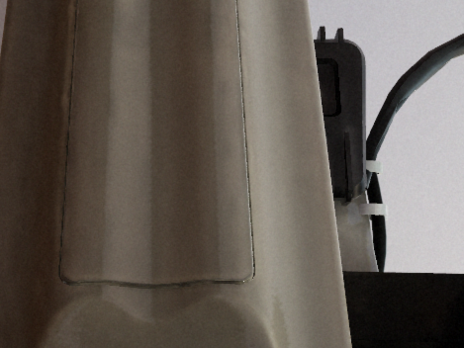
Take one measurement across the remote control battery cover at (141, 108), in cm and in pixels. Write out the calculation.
True size ~ 2.3 cm
Edge pixels: (71, 108), (243, 108)
Apparent size = 243 - 71 = 172 px
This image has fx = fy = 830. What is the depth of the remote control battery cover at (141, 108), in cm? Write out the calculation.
Distance = focal length * true size / apparent size = 830 * 2.3 / 172 = 11.1 cm
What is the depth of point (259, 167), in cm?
11.1
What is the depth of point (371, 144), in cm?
26.7
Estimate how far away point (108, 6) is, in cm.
12.2
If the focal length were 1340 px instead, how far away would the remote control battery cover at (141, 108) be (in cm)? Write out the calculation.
Distance = focal length * true size / apparent size = 1340 * 2.3 / 172 = 17.9 cm
